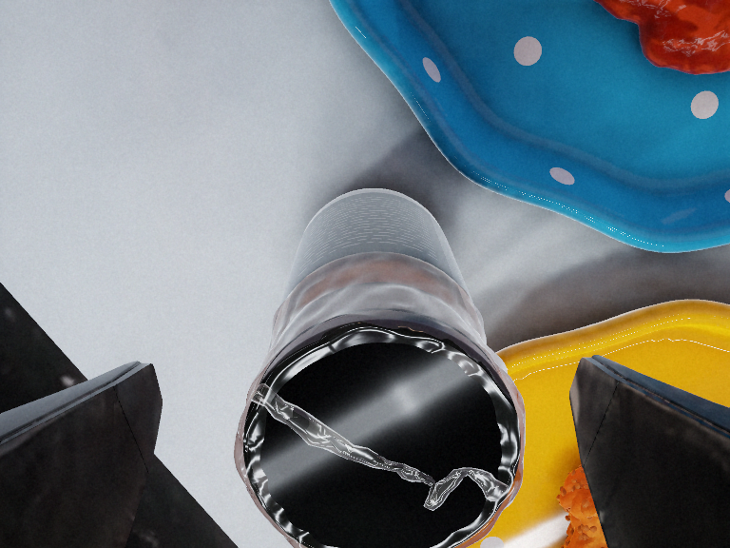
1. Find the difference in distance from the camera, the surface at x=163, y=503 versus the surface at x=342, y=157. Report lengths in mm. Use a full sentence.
The difference in camera distance, the surface at x=163, y=503 minus the surface at x=342, y=157, is 42 millimeters.
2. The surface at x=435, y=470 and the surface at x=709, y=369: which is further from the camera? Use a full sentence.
Between the surface at x=435, y=470 and the surface at x=709, y=369, the one lying at greater depth is the surface at x=709, y=369.
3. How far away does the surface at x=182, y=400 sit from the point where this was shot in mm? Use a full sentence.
The distance from the camera to the surface at x=182, y=400 is 218 millimeters.
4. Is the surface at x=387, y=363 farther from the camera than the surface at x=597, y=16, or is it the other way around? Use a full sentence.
Between the surface at x=387, y=363 and the surface at x=597, y=16, the more distant from the lens is the surface at x=597, y=16.
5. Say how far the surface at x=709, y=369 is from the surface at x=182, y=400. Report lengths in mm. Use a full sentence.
The estimated distance from the surface at x=182, y=400 to the surface at x=709, y=369 is 152 millimeters.
